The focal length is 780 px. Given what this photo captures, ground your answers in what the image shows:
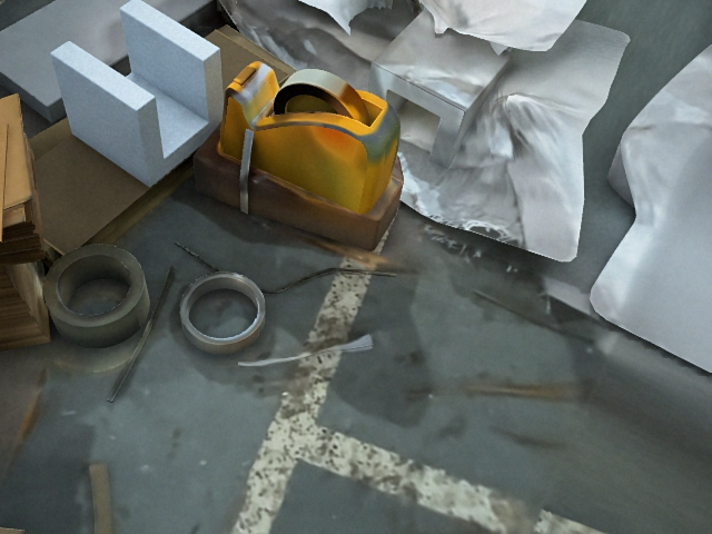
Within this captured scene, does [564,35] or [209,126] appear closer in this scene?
[209,126]

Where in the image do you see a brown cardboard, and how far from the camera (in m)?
(67, 174), 0.892 m

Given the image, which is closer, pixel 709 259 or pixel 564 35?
pixel 709 259

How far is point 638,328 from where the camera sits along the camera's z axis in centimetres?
89.0

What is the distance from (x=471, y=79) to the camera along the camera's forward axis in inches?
36.40

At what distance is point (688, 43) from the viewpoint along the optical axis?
3.946 ft

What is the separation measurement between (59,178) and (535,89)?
562mm

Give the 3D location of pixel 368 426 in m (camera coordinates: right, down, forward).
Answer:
(0.013, 0.165, 0.802)

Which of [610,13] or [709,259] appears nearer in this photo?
[709,259]

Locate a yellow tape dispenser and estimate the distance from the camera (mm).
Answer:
[357,175], 826 mm

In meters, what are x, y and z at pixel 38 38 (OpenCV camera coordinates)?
(-0.419, -0.302, 1.024)

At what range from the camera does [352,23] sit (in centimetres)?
111.5

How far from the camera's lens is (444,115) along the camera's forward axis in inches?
36.11

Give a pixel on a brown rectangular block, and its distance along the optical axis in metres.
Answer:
(258, 184), 0.888 metres

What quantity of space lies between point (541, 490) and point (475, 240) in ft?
1.012

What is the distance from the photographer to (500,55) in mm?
954

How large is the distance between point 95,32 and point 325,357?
55.7 cm

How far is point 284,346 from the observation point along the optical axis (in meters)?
0.843

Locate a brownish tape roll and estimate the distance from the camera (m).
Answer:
(75, 261), 0.820 m

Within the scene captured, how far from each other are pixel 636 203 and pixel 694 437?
0.989 ft

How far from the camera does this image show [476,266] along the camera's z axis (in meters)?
0.928
